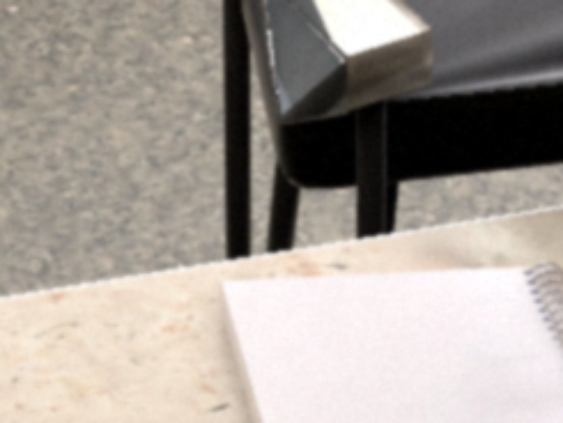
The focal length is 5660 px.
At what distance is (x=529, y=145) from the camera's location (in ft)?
14.234

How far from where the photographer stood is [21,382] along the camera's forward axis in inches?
134.30

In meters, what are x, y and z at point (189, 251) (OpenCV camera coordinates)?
(-0.081, 0.035, 4.975)

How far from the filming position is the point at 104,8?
5312 mm

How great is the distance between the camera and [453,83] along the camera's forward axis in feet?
14.242

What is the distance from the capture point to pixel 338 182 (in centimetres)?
432.4

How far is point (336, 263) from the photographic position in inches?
138.40

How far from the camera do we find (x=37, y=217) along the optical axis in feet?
16.473

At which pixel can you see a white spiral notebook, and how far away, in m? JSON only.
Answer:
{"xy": [504, 419], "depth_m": 3.338}

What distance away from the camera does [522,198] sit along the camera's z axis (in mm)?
5042

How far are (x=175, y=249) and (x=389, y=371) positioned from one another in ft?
5.270

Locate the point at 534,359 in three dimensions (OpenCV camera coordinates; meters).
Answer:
(0.152, 0.089, 3.389)
